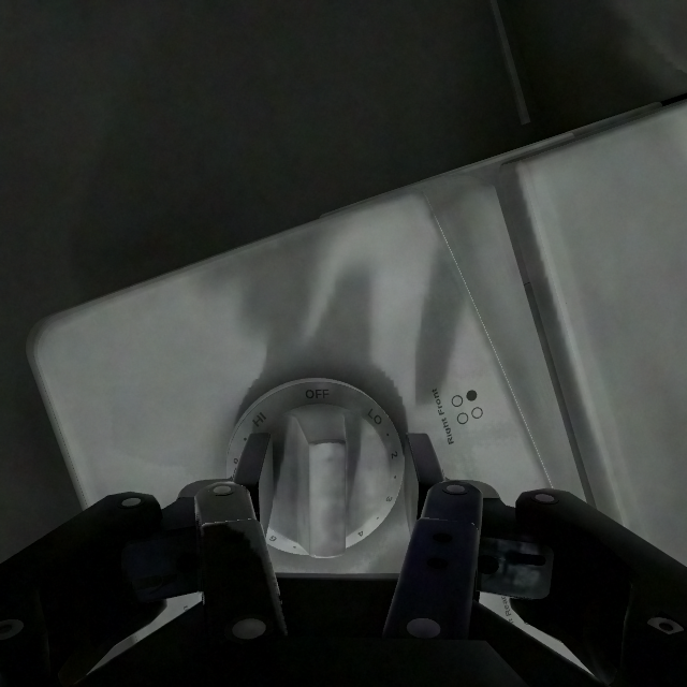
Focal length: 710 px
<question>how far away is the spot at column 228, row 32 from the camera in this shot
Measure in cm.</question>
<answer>around 30.7 centimeters</answer>
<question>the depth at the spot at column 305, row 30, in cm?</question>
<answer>around 32.1 centimeters</answer>
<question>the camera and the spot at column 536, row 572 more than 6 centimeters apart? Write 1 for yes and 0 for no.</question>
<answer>1</answer>
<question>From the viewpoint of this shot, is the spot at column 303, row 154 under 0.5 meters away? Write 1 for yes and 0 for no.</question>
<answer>1</answer>
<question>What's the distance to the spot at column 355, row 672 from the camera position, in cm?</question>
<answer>around 6.6 centimeters</answer>
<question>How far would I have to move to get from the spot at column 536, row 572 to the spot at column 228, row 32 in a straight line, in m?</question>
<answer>around 0.257 meters</answer>
